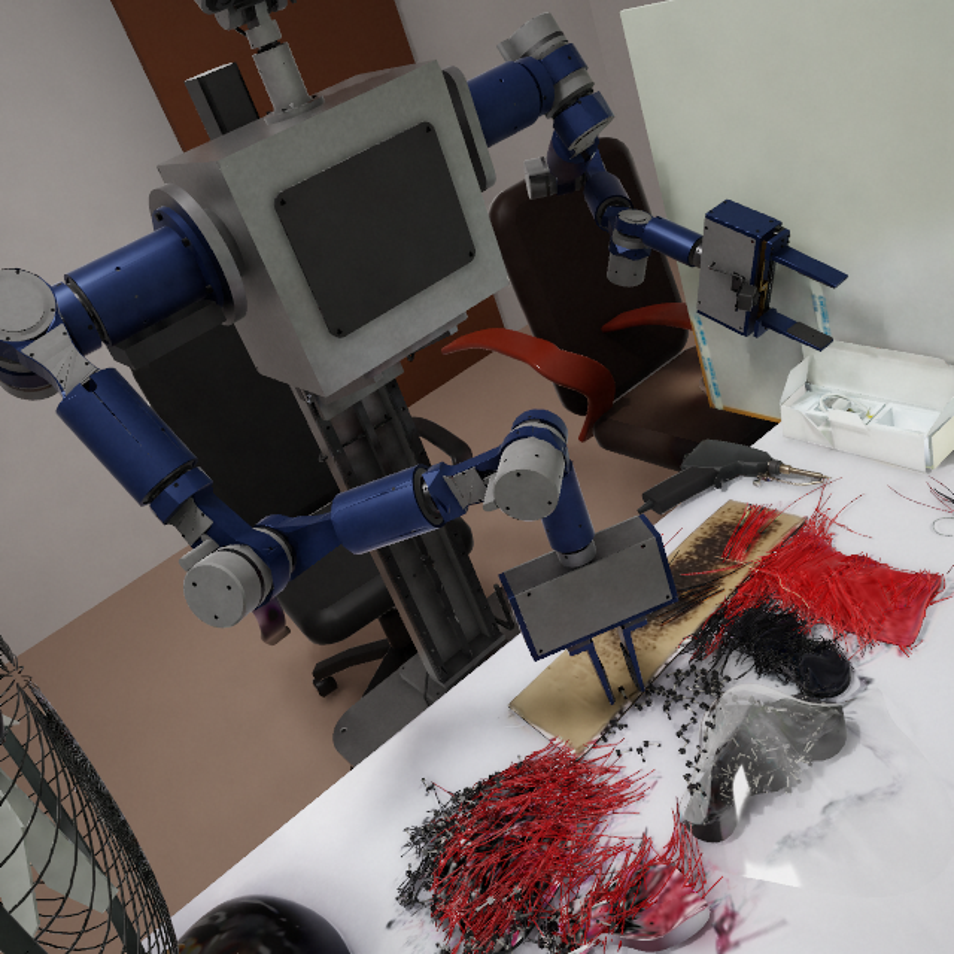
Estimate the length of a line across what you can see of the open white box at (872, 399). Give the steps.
True span ~ 13.7 cm
Endpoints: (859, 454), (886, 349)
Span in pixels = sqrt((886 - 859)**2 + (454 - 349)**2) = 108 px
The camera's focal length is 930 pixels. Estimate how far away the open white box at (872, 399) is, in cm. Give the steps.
Distance from the camera = focal length * true span / span in pixels = 930 * 13.7 / 108 = 118.0 cm
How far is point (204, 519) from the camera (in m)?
0.830
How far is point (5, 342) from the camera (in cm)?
81.6
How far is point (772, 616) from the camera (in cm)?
99.4
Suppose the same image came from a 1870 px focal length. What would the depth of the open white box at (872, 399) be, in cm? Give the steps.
Distance from the camera = focal length * true span / span in pixels = 1870 * 13.7 / 108 = 237.2 cm
